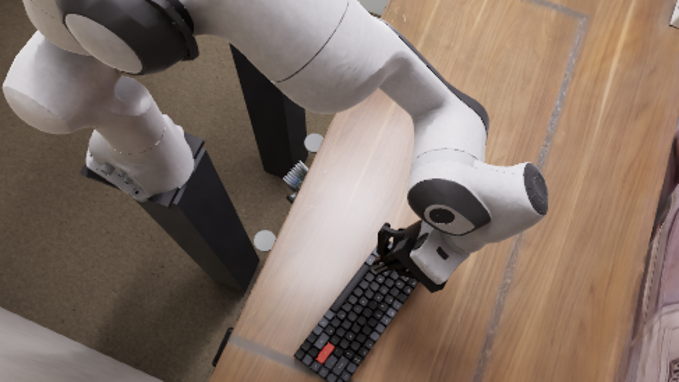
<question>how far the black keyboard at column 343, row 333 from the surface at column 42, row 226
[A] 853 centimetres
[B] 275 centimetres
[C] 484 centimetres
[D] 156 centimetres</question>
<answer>[D]</answer>
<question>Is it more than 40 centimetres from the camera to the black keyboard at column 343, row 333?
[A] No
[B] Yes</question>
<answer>[B]</answer>
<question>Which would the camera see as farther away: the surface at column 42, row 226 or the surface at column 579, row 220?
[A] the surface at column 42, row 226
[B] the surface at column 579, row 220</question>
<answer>[A]</answer>
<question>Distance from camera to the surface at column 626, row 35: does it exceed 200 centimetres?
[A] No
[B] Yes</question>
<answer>[A]</answer>
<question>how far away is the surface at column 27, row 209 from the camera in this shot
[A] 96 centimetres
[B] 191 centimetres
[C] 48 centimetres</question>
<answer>[B]</answer>
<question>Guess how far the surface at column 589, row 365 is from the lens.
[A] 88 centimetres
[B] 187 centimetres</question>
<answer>[A]</answer>
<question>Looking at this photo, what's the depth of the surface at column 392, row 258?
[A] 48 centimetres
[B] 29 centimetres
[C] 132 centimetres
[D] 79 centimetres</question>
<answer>[D]</answer>
